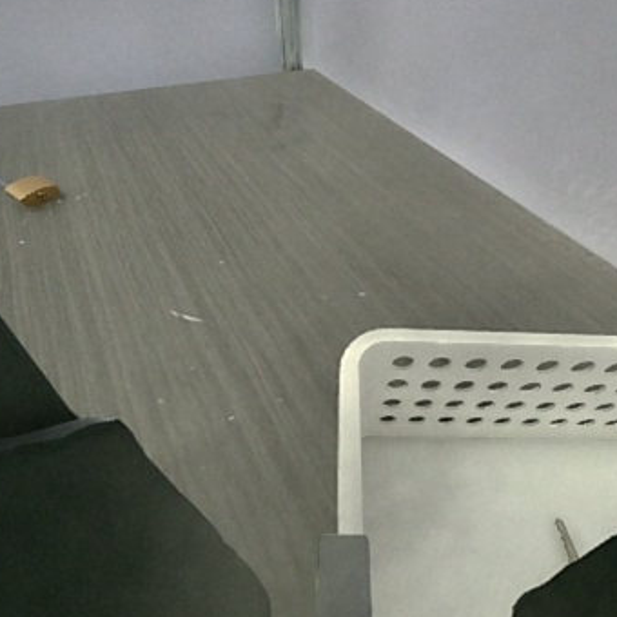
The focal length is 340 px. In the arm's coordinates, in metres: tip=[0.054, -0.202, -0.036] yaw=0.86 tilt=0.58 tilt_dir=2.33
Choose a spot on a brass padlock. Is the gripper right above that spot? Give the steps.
Brass padlock: pixel (39, 186)
Going straight down, the gripper lands at: (360, 584)
Offset right in the picture ≈ -0.266 m
Offset up in the picture ≈ 0.268 m
Picture right, in the arm's axes = (cos(yaw), sin(yaw)) = (cos(0.86), sin(0.86)) = (0.652, 0.758)
Picture up, in the arm's axes = (-sin(yaw), cos(yaw)) = (-0.758, 0.652)
Move = offset right * picture right + offset up * picture up = -0.266 * (0.652, 0.758) + 0.268 * (-0.758, 0.652) = (-0.377, -0.027) m
New position = tip + move = (0.054, -0.202) + (-0.377, -0.027) = (-0.323, -0.229) m
Length of the move = sqrt((-0.377)^2 + (-0.027)^2) = 0.378 m
Lined up (within 0.02 m)? 0.378 >= 0.02, so no
